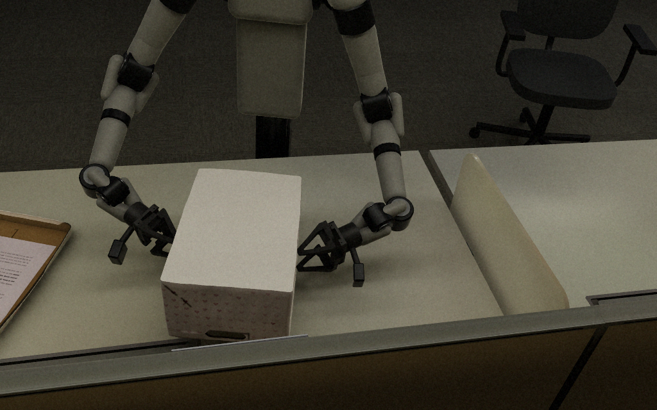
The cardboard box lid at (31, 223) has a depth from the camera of five feet.
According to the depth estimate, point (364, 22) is four feet from the camera.
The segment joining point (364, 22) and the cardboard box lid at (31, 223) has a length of three feet.
